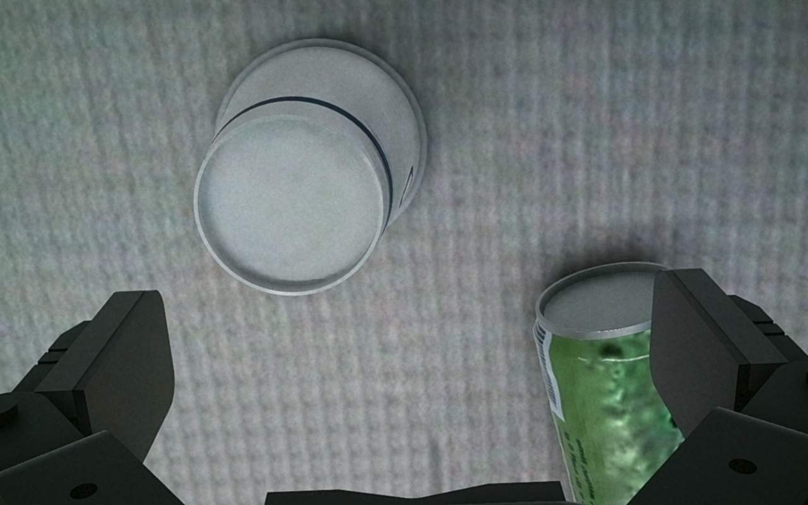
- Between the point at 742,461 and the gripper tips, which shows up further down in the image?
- The point at 742,461.
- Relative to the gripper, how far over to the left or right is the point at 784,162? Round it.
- 14 cm right.
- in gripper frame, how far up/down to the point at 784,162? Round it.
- 1 cm down.
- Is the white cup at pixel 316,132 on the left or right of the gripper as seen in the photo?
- Left.
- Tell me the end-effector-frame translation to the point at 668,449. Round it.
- 9 cm right, 9 cm down, 10 cm forward.
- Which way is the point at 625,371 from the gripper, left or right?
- Right.
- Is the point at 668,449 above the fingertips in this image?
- No.
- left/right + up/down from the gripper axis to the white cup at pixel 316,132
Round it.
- 2 cm left, 2 cm up.
